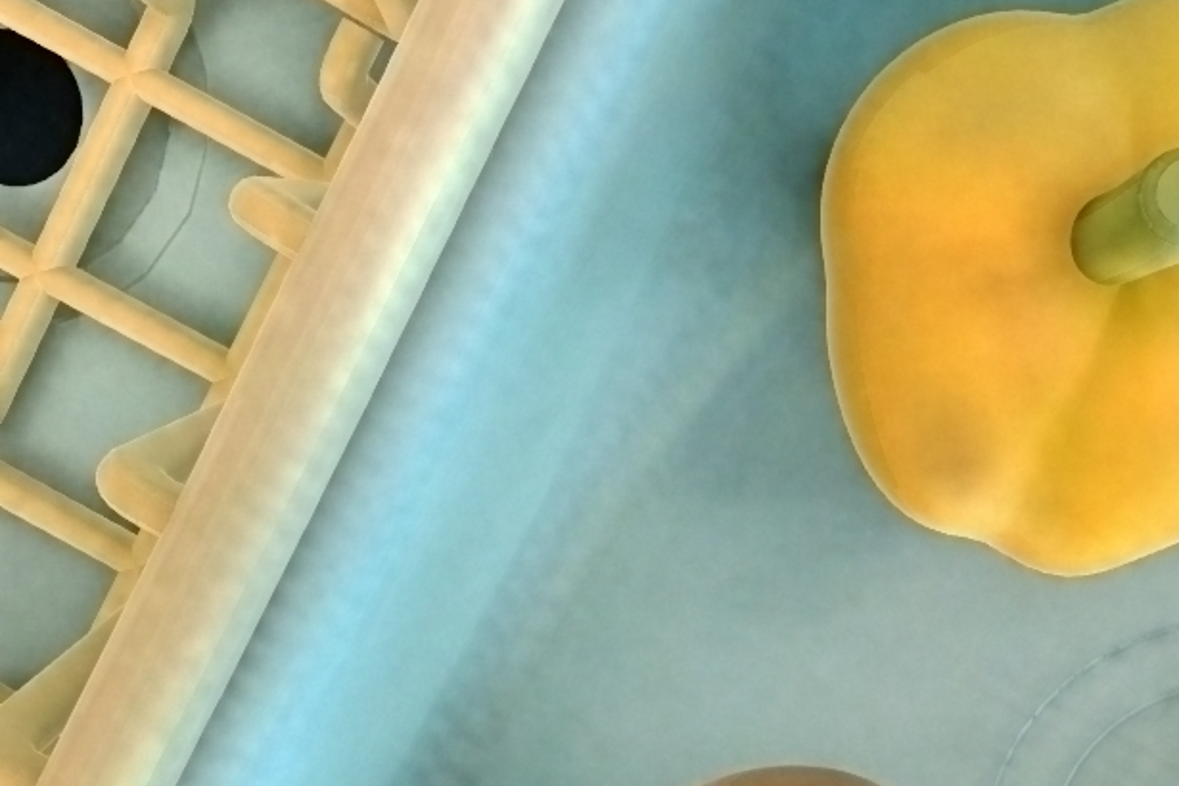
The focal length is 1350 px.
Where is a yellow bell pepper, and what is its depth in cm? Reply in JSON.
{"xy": [1153, 275], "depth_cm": 10.8}
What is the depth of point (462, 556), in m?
0.140
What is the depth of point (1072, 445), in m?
0.109
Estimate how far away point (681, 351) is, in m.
0.160
